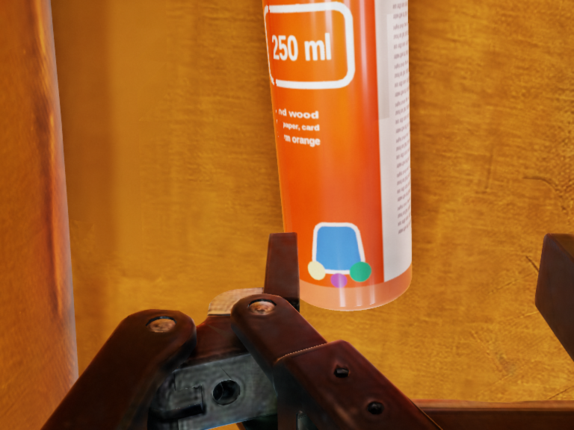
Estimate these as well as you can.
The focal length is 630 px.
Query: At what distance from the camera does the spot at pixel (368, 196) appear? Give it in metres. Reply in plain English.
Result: The spot at pixel (368, 196) is at a depth of 0.216m.
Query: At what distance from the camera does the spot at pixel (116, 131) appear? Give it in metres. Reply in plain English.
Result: The spot at pixel (116, 131) is at a depth of 0.268m.
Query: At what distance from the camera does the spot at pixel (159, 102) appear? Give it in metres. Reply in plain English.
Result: The spot at pixel (159, 102) is at a depth of 0.261m.
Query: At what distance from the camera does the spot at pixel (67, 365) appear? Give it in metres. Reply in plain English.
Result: The spot at pixel (67, 365) is at a depth of 0.260m.
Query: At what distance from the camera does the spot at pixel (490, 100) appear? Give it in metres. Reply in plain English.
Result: The spot at pixel (490, 100) is at a depth of 0.248m.
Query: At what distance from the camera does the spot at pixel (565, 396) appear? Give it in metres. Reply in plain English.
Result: The spot at pixel (565, 396) is at a depth of 0.296m.
